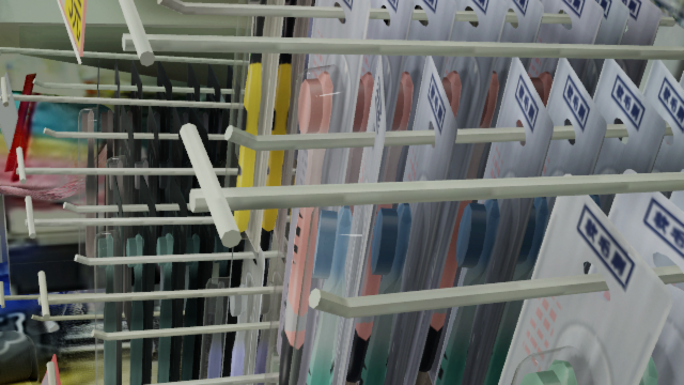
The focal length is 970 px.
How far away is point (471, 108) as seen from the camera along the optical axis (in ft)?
1.403

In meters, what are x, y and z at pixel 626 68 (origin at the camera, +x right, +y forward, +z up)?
(0.132, 0.450, 0.057)

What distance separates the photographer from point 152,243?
0.720m

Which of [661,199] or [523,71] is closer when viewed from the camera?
[661,199]

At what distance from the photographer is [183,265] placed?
737mm

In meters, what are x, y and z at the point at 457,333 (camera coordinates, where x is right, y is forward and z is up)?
(0.044, 0.368, -0.053)

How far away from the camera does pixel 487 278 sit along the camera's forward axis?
36.2 cm

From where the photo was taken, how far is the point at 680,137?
13.63 inches

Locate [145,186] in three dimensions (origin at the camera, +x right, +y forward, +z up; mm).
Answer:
(-146, 721, 4)

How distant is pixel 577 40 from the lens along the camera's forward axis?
432mm

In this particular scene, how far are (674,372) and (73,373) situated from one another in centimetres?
117.9

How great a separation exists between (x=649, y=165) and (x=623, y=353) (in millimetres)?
97

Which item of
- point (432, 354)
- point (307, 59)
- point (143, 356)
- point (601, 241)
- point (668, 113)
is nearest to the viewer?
point (601, 241)

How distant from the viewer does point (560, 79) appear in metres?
0.356

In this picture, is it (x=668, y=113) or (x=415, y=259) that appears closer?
(x=415, y=259)

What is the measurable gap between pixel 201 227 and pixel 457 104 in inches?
14.67

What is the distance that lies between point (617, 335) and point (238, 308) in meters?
0.484

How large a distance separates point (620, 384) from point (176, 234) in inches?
20.92

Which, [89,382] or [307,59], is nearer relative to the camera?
[307,59]

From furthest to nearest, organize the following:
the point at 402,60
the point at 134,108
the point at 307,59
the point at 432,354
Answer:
the point at 134,108 > the point at 307,59 > the point at 432,354 > the point at 402,60

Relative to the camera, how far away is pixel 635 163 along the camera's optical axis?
339 millimetres

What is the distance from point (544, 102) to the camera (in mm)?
448
